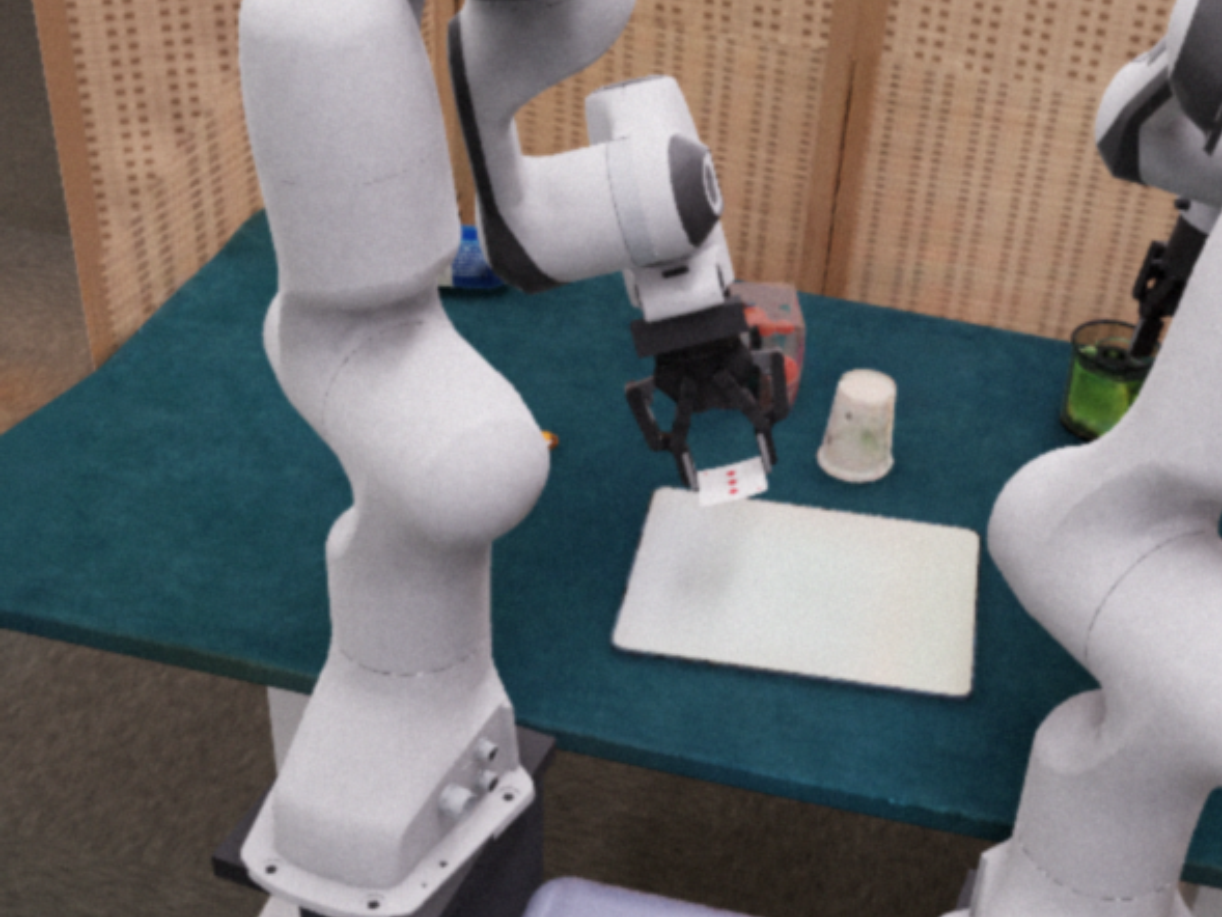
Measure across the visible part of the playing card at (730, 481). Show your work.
Real size ≈ 5.7 cm
Edge pixels: (699, 490), (765, 473)
Apparent size = √((765 − 699)² + (490 − 473)²) = 68 px
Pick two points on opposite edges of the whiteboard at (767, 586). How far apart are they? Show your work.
Real size ≈ 30.4 cm
Edge pixels: (630, 567), (977, 616)
Apparent size = √((977 − 630)² + (616 − 567)²) = 350 px
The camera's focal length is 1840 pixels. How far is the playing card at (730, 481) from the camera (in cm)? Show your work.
Depth = focal length × real size ÷ apparent size = 1840 × 5.7 ÷ 68 = 154.2 cm
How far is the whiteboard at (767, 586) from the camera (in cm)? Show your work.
Depth = focal length × real size ÷ apparent size = 1840 × 30.4 ÷ 350 = 159.8 cm
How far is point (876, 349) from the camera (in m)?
1.94
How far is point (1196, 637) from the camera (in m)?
1.00
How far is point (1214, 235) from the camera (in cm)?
97.0
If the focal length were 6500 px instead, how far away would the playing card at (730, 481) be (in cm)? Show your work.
Depth = focal length × real size ÷ apparent size = 6500 × 5.7 ÷ 68 = 544.9 cm
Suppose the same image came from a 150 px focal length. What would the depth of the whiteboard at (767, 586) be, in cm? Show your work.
Depth = focal length × real size ÷ apparent size = 150 × 30.4 ÷ 350 = 13.0 cm
